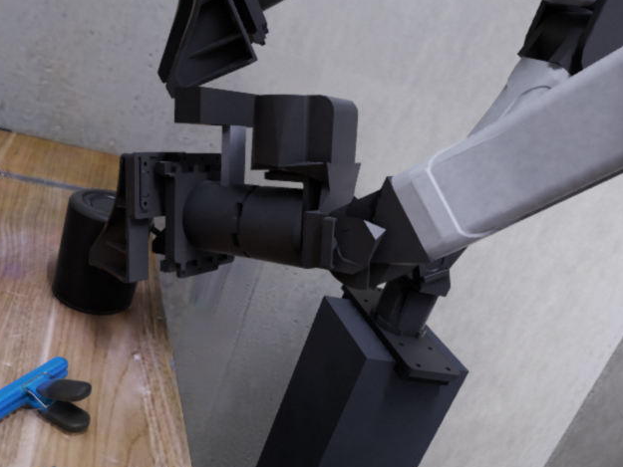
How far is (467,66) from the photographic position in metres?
1.178

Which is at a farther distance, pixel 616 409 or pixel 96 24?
pixel 616 409

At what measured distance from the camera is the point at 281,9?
1027 mm

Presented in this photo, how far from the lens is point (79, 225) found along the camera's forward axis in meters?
0.498

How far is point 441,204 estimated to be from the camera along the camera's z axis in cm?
34.0

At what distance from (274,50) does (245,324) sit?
56.7 centimetres

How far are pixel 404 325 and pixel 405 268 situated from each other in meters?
0.304

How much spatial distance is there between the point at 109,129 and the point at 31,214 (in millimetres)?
364

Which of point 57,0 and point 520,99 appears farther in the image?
point 57,0

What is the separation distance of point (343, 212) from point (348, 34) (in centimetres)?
79.0

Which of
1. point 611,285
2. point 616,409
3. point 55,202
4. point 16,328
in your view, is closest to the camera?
point 16,328

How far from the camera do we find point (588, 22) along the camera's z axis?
1.972 feet

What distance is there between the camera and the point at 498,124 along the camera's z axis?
0.329m

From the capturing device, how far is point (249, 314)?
1.240 m

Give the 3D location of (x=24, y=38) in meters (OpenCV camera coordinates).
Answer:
(-0.470, -0.320, 0.912)

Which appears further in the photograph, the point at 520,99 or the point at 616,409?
the point at 616,409

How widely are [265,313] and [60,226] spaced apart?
25.04 inches

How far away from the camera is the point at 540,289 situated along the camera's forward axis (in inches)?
57.47

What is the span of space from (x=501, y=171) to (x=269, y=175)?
0.157 m

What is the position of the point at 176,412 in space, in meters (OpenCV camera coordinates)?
(-0.107, 0.143, 0.445)

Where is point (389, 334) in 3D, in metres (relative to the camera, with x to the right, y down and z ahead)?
(0.089, 0.120, 0.694)

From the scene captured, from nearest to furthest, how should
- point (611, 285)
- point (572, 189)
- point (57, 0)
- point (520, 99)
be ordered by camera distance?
point (572, 189), point (520, 99), point (57, 0), point (611, 285)

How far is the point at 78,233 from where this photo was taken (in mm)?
500
